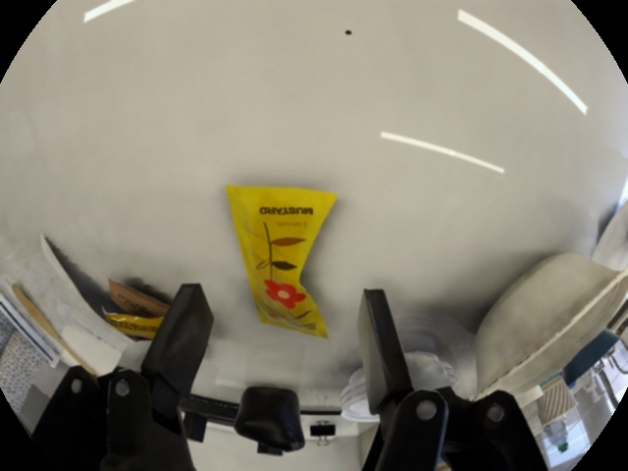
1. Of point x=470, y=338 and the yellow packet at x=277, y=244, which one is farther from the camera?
Point x=470, y=338
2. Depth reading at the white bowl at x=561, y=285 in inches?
2.9 in
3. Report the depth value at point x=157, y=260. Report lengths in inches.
4.0 in
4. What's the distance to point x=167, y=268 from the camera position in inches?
4.1 in
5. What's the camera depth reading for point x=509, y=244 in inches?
3.8 in
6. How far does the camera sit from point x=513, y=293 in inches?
4.1 in
